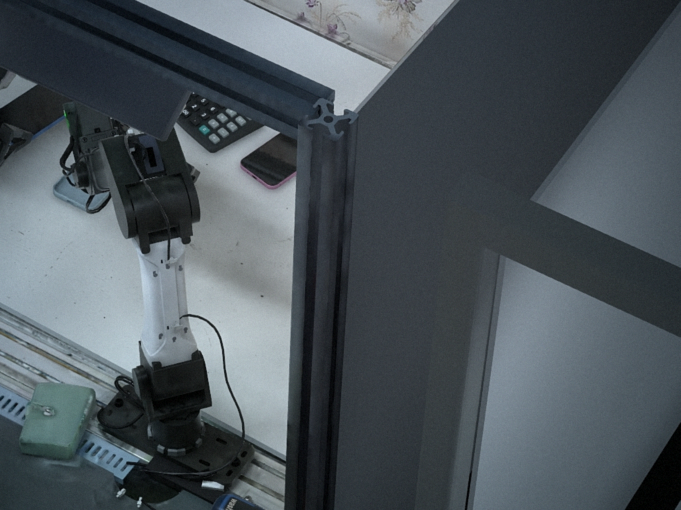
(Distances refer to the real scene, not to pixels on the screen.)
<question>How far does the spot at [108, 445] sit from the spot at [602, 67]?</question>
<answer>roughly 2.6 feet</answer>
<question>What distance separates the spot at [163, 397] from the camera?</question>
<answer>roughly 10.0 feet</answer>
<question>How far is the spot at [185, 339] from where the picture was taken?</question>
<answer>roughly 9.8 feet</answer>
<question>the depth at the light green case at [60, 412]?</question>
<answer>roughly 10.2 feet</answer>
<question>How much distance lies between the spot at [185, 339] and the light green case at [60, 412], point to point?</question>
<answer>roughly 0.7 feet</answer>
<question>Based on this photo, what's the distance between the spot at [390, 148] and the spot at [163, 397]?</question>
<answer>roughly 2.7 feet</answer>
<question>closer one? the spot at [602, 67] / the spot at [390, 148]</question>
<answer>the spot at [390, 148]</answer>
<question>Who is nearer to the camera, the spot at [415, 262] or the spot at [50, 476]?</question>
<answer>the spot at [415, 262]</answer>
